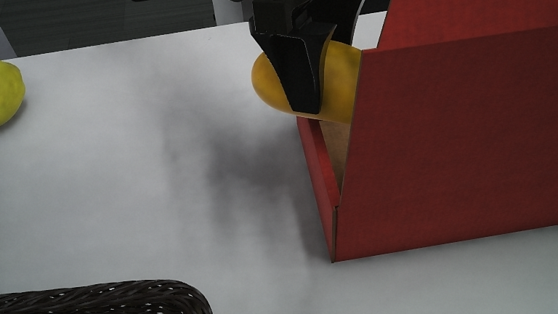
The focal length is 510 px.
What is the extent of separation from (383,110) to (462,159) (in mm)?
90

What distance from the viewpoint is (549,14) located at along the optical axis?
22.9cm

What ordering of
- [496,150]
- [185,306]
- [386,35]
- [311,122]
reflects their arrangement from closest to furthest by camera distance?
[386,35] → [185,306] → [496,150] → [311,122]

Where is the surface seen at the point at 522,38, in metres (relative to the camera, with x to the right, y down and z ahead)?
(0.111, -0.054, 0.234)

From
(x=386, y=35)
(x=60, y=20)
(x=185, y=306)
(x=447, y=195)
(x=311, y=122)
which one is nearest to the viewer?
(x=386, y=35)

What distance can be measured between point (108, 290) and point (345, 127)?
0.930ft

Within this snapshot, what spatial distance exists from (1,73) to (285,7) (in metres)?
0.371

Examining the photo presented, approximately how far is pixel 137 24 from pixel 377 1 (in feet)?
4.331

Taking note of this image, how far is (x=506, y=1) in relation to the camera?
0.225 m

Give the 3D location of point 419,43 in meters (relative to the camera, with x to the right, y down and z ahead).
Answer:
(0.062, -0.050, 0.227)

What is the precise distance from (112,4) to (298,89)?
192.5 centimetres

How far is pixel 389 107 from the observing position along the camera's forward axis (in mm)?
263

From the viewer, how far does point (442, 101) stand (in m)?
0.266

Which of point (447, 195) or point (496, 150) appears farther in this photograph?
point (447, 195)

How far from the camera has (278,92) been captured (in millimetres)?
361

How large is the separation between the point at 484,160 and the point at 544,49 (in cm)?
10.2

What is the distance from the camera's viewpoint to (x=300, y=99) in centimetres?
35.3

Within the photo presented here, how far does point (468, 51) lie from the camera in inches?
9.29

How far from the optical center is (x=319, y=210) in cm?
44.2

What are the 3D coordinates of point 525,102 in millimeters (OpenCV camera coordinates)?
(135, -30, 280)

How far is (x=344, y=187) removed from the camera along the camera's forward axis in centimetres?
33.1

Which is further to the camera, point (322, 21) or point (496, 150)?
point (322, 21)
